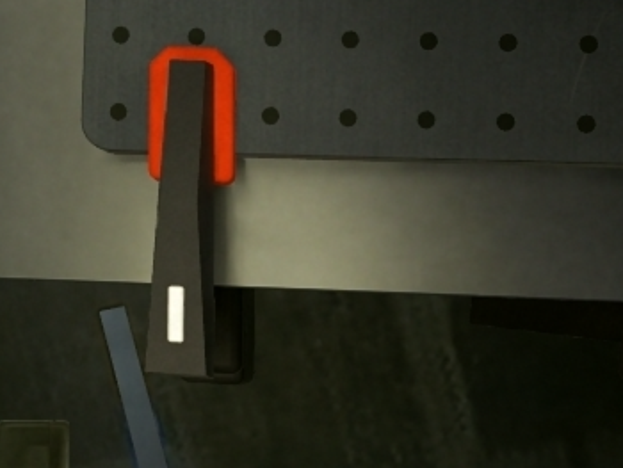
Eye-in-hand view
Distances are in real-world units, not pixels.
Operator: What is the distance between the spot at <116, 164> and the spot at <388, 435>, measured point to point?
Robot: 0.85 m.
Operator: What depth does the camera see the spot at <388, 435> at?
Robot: 1.34 m.
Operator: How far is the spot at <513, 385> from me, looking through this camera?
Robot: 1.34 m.
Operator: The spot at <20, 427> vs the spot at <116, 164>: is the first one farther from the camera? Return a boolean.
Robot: False
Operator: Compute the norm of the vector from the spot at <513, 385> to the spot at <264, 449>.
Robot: 0.22 m.
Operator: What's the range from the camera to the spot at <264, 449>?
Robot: 1.35 m.
